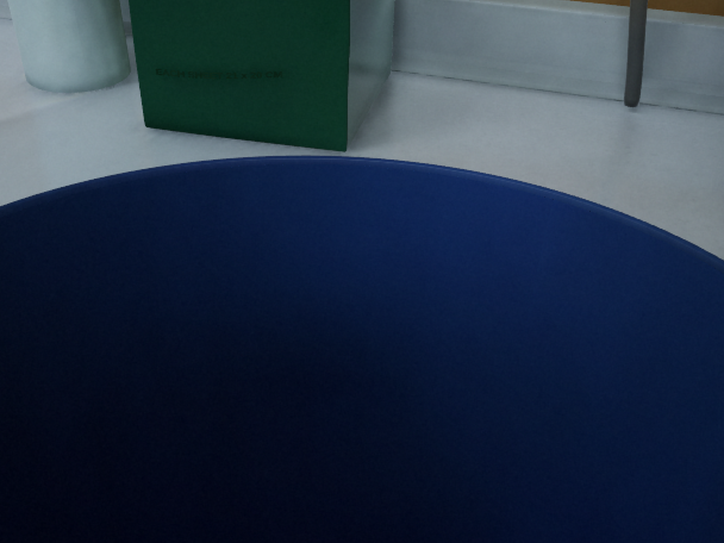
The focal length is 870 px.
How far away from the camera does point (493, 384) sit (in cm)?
11.0

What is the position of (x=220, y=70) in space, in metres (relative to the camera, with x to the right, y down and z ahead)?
(-0.073, -0.103, 0.449)

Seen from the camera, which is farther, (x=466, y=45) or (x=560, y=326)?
(x=466, y=45)

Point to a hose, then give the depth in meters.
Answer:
[634, 95], 0.501 meters

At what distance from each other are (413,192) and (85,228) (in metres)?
0.04

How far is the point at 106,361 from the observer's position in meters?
0.10

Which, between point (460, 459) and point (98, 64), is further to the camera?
point (98, 64)

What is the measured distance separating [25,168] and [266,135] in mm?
123

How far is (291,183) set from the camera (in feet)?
0.34

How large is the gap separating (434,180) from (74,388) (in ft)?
0.16

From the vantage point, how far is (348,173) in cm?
10.4

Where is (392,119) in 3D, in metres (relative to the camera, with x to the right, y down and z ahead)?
(0.017, -0.086, 0.496)

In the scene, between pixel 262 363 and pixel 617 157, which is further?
pixel 617 157

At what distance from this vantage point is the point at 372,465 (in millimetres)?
122

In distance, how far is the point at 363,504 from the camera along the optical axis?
12.5cm

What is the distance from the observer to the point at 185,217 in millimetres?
102

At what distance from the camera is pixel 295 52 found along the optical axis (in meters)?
0.43

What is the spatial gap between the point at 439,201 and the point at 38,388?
51 mm
